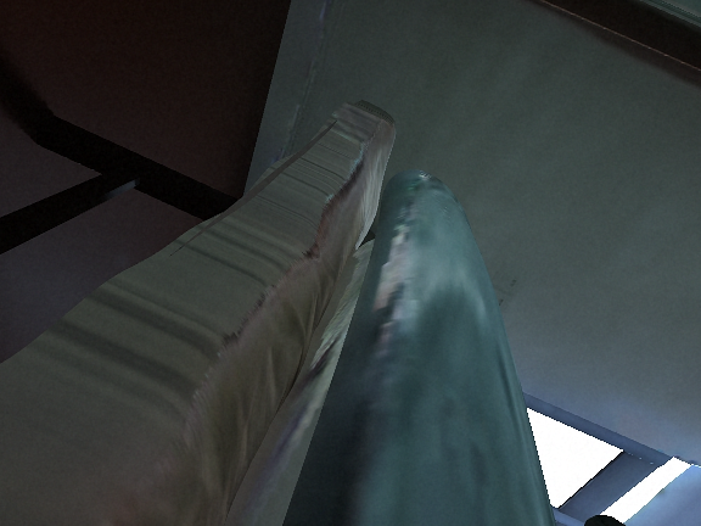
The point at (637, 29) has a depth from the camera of 41.2 inches.
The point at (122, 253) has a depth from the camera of 35.7 inches.
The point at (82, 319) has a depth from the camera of 5.8 inches.
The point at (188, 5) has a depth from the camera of 30.3 inches.
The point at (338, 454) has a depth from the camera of 2.7 inches.
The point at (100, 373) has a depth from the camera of 5.3 inches.
